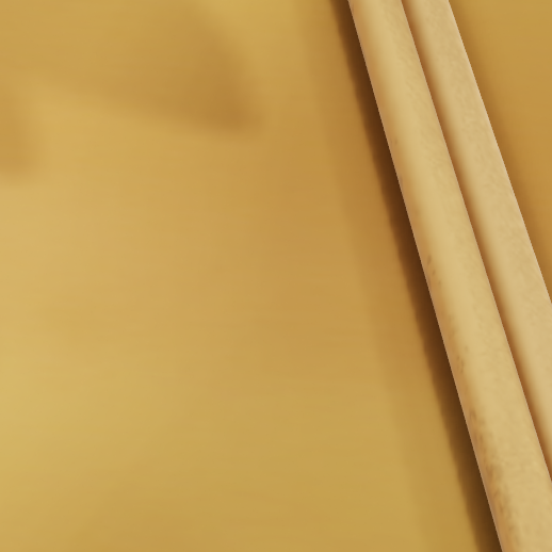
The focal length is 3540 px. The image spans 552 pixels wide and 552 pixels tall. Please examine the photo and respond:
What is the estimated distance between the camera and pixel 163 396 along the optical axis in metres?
0.381

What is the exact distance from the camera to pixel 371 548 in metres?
0.366

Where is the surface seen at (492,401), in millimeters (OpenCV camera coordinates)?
(23, 13, 372)

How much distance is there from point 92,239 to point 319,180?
0.090 ft

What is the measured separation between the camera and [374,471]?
14.70 inches

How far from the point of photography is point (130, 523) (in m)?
0.368

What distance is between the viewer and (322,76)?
1.368 feet

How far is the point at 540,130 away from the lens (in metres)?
0.411

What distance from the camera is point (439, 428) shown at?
1.239 ft

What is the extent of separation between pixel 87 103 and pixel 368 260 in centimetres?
4.1

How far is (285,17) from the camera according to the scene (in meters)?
0.424

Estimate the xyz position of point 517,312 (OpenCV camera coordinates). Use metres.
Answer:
(0.026, 0.004, 0.382)

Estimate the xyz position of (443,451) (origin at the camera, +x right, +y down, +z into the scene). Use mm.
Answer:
(18, 19, 376)

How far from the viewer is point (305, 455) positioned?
37.5 cm
